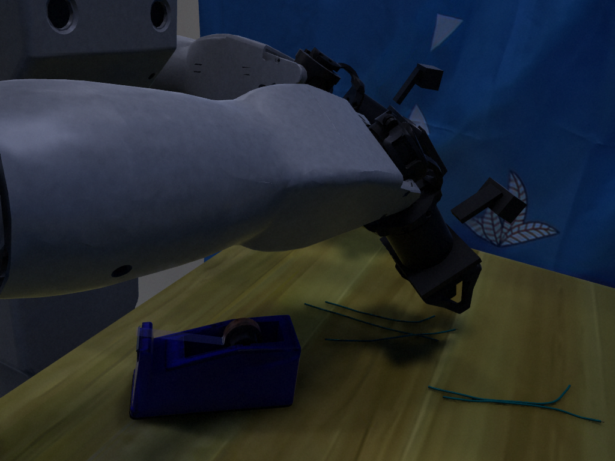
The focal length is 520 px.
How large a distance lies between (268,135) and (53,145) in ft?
0.431

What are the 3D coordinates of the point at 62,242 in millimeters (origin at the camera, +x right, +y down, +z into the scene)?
(-103, 5, 219)

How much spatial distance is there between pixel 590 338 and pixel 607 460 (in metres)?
0.212

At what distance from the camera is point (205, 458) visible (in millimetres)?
427

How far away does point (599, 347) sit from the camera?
0.641 m

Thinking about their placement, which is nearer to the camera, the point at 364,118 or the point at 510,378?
the point at 364,118

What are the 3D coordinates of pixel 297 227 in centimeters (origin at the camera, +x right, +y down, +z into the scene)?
(-0.7, -0.2, 35.6)

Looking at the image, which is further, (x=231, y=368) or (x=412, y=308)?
(x=412, y=308)

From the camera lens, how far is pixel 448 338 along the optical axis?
2.037 ft

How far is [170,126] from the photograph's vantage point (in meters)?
0.256

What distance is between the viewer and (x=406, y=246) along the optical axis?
19.50 inches

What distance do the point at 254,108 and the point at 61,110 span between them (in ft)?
0.427

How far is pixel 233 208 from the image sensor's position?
0.285m

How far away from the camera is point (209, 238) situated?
28.3 centimetres

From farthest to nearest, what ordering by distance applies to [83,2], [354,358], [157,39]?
[354,358] → [157,39] → [83,2]

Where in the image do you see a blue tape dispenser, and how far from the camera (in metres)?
(259,379), 0.466 metres

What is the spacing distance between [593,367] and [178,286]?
502mm

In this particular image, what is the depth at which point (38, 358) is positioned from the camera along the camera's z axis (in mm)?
578
